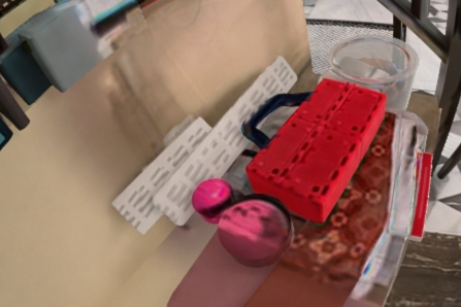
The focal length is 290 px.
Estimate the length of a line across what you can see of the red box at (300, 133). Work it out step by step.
Real size: about 15.4 cm
Endpoints: (254, 109), (359, 163)
Size in the image = sqrt((359 - 254)^2 + (163 - 109)^2) = 118 px
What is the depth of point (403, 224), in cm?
26.6
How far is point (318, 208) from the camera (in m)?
0.272
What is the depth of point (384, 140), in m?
0.357
